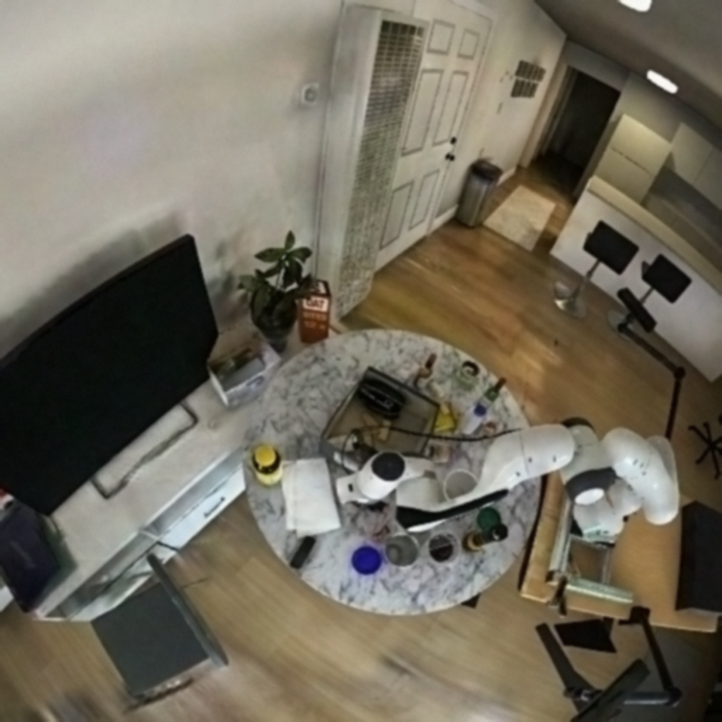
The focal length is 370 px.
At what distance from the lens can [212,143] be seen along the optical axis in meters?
0.978

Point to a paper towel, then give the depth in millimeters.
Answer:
(286,477), 1058 millimeters

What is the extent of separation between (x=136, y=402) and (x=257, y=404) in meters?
0.422

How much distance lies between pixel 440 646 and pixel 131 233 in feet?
7.018

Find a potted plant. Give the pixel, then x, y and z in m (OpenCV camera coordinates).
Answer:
(278,313), at (-0.302, -0.173, 1.304)

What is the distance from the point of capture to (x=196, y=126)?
34.90 inches

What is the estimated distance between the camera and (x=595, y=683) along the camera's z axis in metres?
1.193

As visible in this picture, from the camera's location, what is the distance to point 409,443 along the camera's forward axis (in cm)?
118.6

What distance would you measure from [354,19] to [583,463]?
1.590m

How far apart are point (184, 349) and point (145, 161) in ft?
2.037

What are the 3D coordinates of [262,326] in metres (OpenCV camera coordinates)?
(-0.354, -0.125, 1.283)

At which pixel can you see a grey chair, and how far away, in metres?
(161, 618), 0.913 metres

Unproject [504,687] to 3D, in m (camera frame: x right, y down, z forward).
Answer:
(0.727, 1.657, 1.223)

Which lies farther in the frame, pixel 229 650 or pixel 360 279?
pixel 360 279

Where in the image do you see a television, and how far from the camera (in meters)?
[126,374], 0.961 meters

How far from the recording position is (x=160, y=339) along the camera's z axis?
3.331 feet

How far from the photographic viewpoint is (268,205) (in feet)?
4.605

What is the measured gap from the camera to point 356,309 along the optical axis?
8.373 feet

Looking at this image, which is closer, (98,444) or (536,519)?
(98,444)

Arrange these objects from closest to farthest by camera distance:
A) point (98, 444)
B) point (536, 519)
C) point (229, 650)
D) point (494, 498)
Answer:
point (494, 498)
point (98, 444)
point (536, 519)
point (229, 650)

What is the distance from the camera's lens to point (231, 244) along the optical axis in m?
1.373
